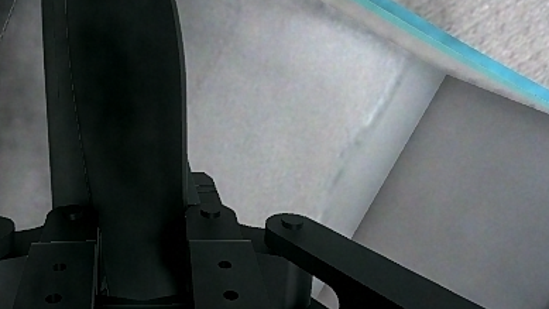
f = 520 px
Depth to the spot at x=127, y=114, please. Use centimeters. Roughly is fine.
11 centimeters from the camera.
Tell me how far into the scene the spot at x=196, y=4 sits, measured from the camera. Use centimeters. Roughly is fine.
I'd estimate 20 centimeters.
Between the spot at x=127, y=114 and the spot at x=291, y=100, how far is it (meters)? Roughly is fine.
Approximately 0.13 meters.
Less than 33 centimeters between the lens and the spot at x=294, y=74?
Yes
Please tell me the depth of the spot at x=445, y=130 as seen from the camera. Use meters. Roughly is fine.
Depth: 0.24 meters.
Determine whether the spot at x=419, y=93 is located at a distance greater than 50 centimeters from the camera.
No
